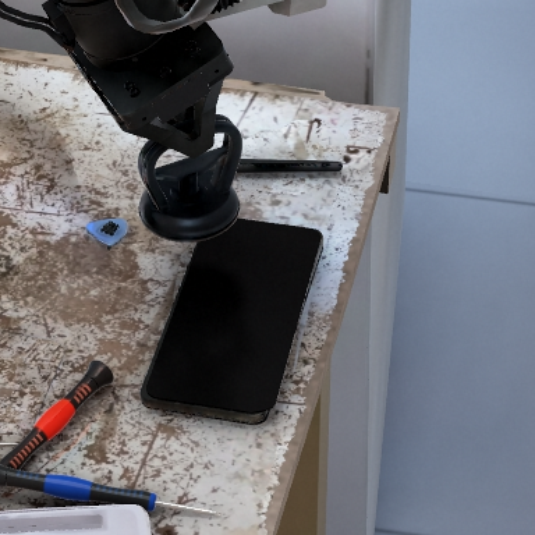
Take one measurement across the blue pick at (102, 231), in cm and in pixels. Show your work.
Real size ≈ 2.3 cm
Opposite edges: (88, 231), (126, 231)
Apparent size = 126 − 88 = 38 px
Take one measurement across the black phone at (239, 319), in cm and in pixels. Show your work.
Real size ≈ 7.4 cm
Opposite edges: (174, 301), (295, 336)
Apparent size = √((295 − 174)² + (336 − 301)²) = 126 px
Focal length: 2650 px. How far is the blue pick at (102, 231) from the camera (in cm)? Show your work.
Depth = focal length × real size ÷ apparent size = 2650 × 2.3 ÷ 38 = 160.4 cm
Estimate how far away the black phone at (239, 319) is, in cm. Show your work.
Depth = focal length × real size ÷ apparent size = 2650 × 7.4 ÷ 126 = 155.6 cm
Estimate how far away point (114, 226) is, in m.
1.560
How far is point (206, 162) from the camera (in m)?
1.486
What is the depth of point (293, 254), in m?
1.525
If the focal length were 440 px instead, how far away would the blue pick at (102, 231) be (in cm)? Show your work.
Depth = focal length × real size ÷ apparent size = 440 × 2.3 ÷ 38 = 26.6 cm
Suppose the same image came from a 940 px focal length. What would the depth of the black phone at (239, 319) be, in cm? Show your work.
Depth = focal length × real size ÷ apparent size = 940 × 7.4 ÷ 126 = 55.2 cm
